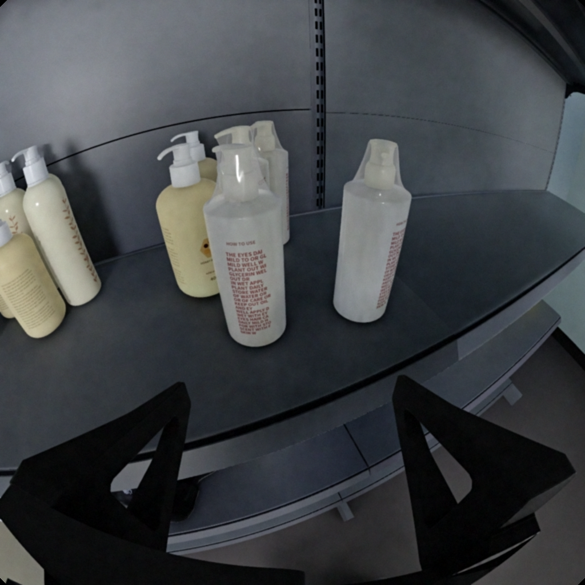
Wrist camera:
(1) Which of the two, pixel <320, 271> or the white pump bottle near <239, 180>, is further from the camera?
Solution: Pixel <320, 271>.
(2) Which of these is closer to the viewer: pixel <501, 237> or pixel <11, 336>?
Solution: Pixel <11, 336>.
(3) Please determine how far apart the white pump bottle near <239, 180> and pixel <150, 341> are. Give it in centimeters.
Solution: 19.1 centimetres.
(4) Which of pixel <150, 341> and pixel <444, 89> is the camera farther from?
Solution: Pixel <444, 89>.
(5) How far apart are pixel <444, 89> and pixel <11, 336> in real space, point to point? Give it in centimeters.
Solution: 90.2 centimetres.
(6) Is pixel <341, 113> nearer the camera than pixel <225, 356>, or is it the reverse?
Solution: Pixel <225, 356>.
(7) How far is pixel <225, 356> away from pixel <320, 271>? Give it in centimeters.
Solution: 16.4 centimetres.
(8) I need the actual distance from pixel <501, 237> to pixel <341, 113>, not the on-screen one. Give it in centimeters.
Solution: 38.7 centimetres.
